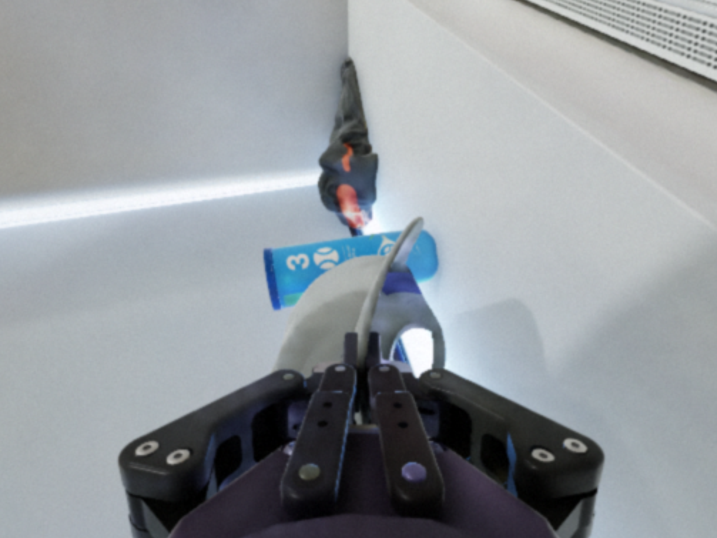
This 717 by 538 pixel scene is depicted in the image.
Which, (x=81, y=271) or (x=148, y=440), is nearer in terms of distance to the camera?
(x=148, y=440)

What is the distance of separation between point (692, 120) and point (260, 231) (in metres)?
0.717

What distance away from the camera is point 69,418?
0.511 metres

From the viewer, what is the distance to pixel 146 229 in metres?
0.821

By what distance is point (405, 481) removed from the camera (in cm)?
7.7

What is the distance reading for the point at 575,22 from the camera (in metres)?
0.416

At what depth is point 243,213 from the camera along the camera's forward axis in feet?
2.811

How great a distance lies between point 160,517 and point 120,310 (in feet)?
2.254

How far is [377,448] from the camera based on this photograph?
0.317 ft

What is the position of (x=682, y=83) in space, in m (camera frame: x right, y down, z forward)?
(0.276, -0.158, 0.305)

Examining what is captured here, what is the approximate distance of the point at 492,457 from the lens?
0.115 m

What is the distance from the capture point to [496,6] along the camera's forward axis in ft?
1.587

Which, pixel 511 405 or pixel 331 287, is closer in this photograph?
pixel 511 405

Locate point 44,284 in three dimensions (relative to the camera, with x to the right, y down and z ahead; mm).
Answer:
(-611, 31, 703)

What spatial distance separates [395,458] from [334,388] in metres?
0.041

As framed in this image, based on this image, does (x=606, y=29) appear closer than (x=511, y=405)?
No

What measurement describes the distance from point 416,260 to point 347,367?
12.31 inches

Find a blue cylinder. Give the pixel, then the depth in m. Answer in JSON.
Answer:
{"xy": [268, 263], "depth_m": 0.409}
